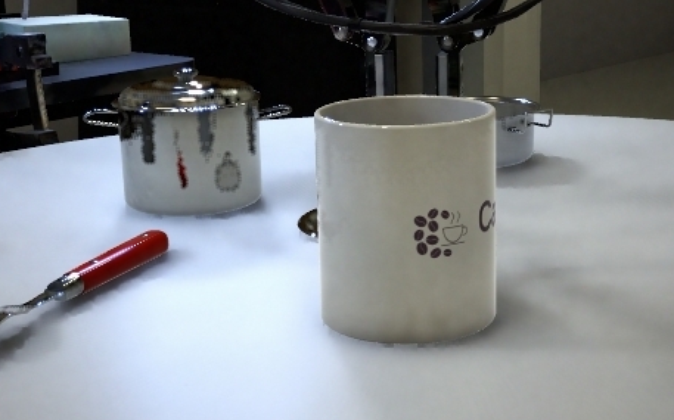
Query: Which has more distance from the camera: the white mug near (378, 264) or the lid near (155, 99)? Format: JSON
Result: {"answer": "lid"}
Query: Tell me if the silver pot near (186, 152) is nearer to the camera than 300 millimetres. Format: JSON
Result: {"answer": false}
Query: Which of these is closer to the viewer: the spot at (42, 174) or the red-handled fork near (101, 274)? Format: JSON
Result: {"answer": "red-handled fork near (101, 274)"}
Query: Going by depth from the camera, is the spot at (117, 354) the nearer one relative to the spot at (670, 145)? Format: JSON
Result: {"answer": true}
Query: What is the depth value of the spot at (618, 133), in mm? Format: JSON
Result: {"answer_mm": 951}
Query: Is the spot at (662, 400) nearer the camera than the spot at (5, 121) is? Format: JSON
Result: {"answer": true}
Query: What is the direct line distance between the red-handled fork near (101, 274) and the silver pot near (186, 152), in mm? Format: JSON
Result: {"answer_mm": 145}
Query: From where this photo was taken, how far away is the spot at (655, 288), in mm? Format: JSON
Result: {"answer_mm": 575}
